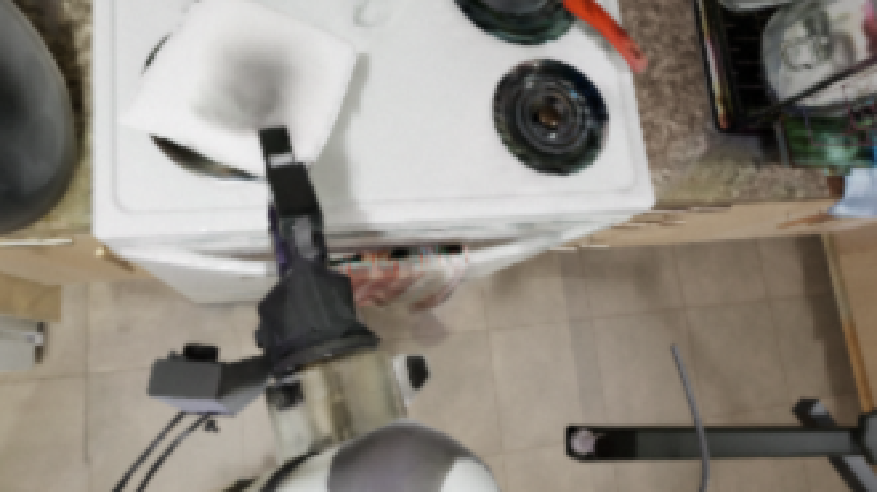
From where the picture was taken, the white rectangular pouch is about 18 inches away.
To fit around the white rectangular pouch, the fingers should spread 6 inches.
